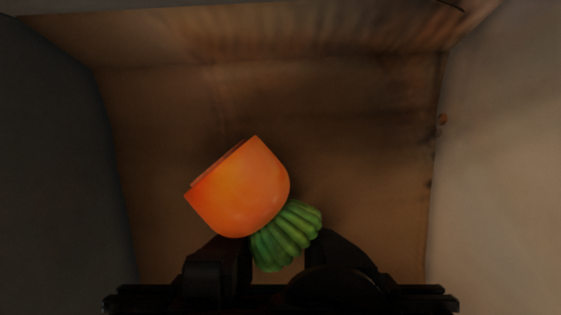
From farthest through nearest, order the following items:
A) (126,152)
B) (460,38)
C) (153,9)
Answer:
(126,152), (460,38), (153,9)

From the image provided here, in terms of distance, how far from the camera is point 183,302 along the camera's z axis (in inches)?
2.80

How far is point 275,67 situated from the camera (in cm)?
11.4

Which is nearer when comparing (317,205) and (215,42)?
(215,42)

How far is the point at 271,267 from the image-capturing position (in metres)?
0.096

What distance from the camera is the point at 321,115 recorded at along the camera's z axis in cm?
12.4

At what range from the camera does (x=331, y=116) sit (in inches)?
4.89

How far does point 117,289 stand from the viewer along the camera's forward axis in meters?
0.084

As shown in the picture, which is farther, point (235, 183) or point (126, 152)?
point (126, 152)

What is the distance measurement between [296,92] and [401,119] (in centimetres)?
4.9

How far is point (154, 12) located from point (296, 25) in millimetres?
44

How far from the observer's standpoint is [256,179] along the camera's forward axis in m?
0.091

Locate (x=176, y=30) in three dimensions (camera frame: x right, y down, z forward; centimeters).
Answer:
(-3.5, -4.2, 9.1)

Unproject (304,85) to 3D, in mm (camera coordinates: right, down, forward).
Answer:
(11, -31, 118)

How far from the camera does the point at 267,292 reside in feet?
0.275

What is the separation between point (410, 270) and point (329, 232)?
6.3 cm

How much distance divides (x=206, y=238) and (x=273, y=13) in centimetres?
10.6
